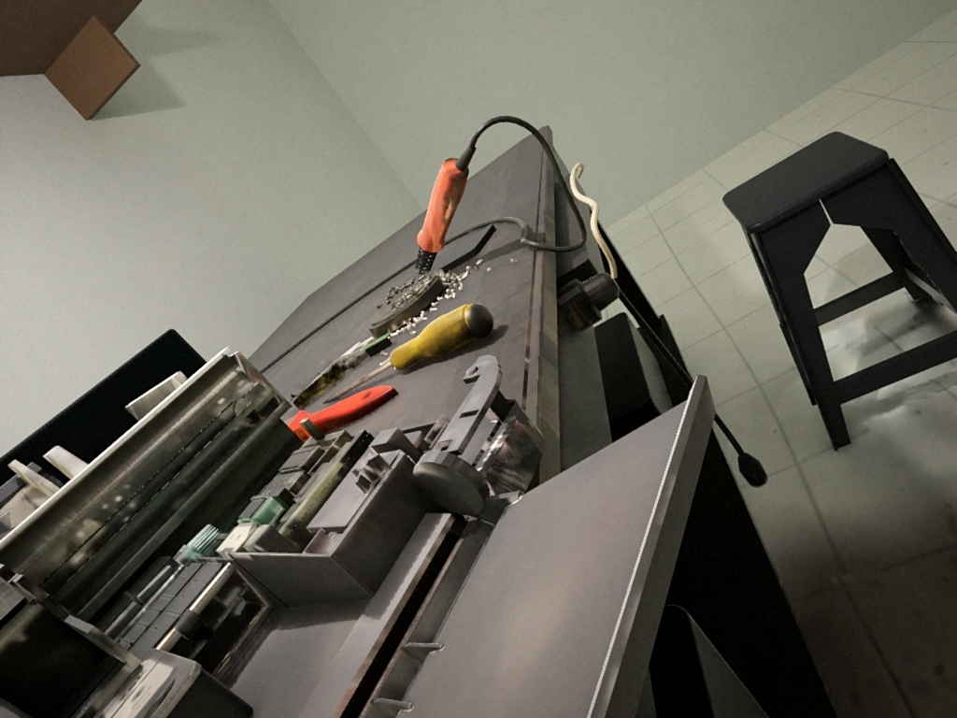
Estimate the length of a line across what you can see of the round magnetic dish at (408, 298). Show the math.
True size ≈ 10.2 cm
Edges: (368, 329), (443, 272)
Size in pixels = √((443 - 368)² + (329 - 272)²) = 94 px
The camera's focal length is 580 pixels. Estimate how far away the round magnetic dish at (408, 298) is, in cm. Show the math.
Distance from the camera = focal length · true size / size in pixels = 580 · 10.2 / 94 = 62.9 cm
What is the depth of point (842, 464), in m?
1.030
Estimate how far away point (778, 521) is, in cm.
101.9
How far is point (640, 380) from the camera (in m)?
1.112
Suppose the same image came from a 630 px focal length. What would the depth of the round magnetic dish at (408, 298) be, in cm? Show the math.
Distance from the camera = focal length · true size / size in pixels = 630 · 10.2 / 94 = 68.4 cm
